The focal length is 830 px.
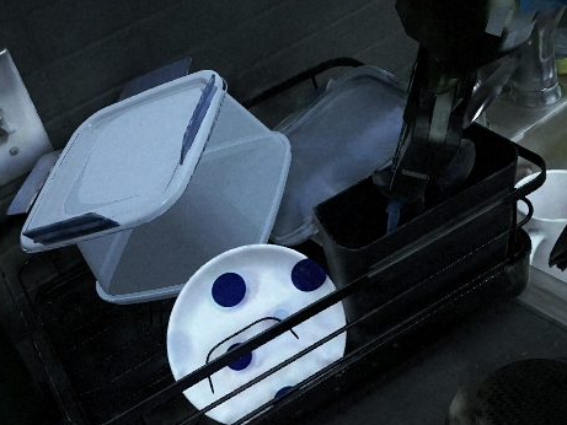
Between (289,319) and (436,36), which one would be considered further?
(289,319)

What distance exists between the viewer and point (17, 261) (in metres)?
0.783

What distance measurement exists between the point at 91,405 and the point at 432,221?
30.8 centimetres

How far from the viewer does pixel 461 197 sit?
0.581 meters

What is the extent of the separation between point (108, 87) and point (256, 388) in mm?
324

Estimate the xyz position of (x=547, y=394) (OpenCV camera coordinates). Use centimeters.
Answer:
(14.1, 9.7, 44.4)

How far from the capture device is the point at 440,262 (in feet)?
2.028

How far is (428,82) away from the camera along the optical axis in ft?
1.508

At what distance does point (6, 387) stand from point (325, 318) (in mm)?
267

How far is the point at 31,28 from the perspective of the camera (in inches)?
28.07

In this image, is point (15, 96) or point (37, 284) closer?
point (15, 96)

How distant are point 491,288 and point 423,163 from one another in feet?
0.695

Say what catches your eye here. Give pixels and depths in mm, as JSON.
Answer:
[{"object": "utensil", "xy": [495, 87], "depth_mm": 591}, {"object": "lid", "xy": [175, 125], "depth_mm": 671}, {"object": "black dish rack", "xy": [132, 360], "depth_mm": 734}]

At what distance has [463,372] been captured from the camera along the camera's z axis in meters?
0.649

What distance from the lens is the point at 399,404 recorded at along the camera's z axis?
638mm

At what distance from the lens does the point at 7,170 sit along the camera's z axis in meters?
0.740

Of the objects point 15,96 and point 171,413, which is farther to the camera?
point 15,96

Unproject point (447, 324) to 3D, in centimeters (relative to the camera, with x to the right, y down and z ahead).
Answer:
(12.9, 8.9, 65.4)
